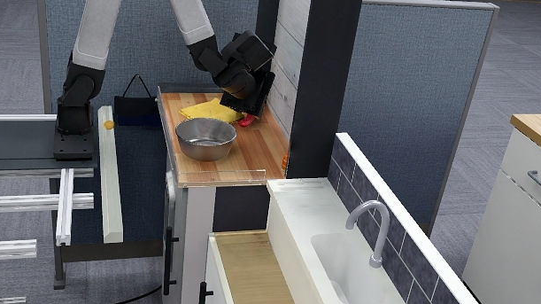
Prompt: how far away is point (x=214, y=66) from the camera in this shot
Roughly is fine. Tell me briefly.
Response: It's roughly 112 cm from the lens.

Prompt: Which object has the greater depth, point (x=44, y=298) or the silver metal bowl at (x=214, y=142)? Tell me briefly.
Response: Point (x=44, y=298) is further.

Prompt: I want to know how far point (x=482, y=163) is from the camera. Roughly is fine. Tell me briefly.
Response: 262 cm or so.

